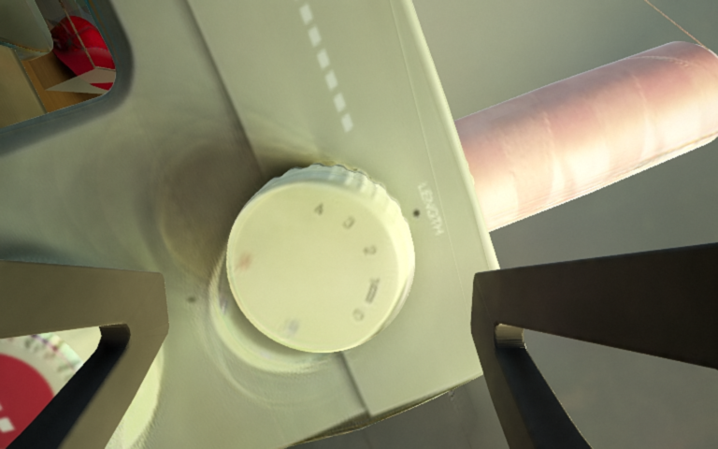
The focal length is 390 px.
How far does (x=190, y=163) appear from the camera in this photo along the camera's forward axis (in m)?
0.119

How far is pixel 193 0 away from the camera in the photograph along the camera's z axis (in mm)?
108

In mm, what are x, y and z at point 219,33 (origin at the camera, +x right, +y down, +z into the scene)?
(-39, -54, 110)

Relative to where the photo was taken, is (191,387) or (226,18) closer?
(226,18)

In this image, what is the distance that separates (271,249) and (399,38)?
2.76 inches

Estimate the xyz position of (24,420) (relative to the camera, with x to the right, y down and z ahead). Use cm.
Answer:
(-9.3, 5.4, 10.9)

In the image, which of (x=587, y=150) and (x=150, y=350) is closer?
(x=150, y=350)

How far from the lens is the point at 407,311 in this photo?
0.423ft

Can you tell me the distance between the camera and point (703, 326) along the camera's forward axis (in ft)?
0.104

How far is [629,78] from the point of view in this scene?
0.148 metres

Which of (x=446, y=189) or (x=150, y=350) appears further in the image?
(x=446, y=189)

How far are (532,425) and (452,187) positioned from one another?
0.075 metres

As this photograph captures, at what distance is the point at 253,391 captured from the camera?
137mm

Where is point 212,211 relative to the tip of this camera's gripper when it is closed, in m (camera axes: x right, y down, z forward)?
(-0.037, -0.021, 0.033)

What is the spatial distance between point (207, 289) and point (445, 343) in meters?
0.081

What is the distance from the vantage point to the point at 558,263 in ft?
0.172

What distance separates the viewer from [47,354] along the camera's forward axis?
10.5 centimetres

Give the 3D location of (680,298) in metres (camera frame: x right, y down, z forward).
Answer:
(0.028, 0.006, 0.034)

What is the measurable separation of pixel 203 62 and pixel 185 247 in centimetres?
5.6

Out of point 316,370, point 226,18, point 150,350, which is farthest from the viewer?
point 316,370

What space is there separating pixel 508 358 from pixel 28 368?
0.122 metres

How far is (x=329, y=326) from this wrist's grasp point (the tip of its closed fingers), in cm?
2.3

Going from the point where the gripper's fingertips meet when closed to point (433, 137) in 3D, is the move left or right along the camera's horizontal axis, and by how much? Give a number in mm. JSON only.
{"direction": "right", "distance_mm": 32}

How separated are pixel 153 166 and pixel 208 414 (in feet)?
0.283

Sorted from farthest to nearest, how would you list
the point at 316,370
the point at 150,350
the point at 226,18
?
the point at 316,370 → the point at 226,18 → the point at 150,350

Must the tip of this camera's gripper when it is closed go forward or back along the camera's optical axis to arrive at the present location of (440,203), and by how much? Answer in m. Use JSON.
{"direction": "forward", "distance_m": 0.034}

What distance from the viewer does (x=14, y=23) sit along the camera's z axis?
0.230 meters
